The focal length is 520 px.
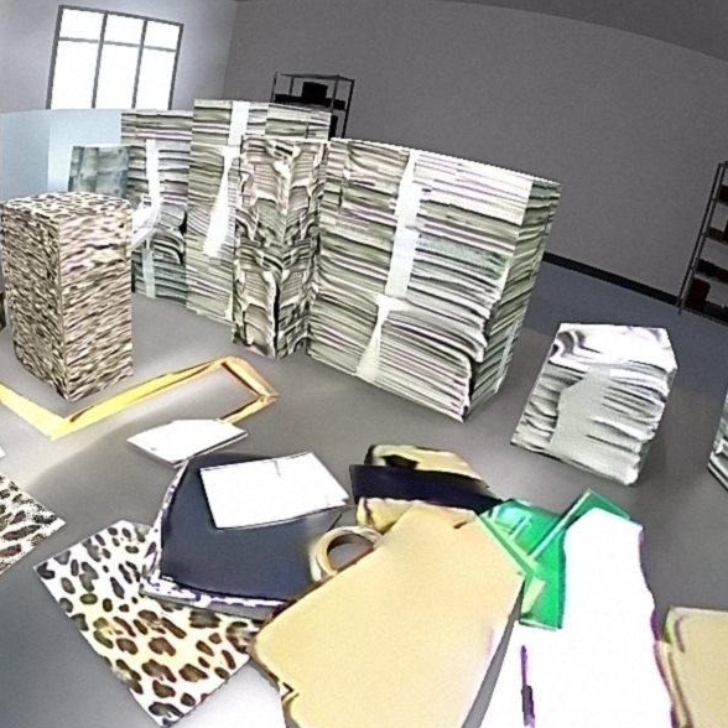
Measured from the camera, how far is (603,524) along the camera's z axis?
1.716 feet

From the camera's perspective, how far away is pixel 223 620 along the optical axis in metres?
0.37

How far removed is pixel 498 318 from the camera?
65.7 cm

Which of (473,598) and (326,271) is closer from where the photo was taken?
(473,598)

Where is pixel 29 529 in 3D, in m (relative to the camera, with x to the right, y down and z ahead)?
(-0.322, 0.149, 0.408)

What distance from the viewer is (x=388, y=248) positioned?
2.296ft

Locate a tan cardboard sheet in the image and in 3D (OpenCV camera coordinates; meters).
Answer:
(715, 663), at (0.322, 0.277, 0.348)

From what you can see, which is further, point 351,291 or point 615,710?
point 351,291

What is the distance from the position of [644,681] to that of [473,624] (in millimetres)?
161

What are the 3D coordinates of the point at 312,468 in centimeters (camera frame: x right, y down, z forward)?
(-5.7, 11.3, 56.0)

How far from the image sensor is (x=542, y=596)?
42.4cm

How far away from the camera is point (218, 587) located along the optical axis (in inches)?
15.39

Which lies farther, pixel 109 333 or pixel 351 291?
pixel 351 291

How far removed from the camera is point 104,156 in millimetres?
818

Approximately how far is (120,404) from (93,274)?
0.17m

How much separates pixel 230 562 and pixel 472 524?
0.24 m

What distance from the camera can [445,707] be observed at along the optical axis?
0.32 m

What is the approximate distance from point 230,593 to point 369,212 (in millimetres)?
516
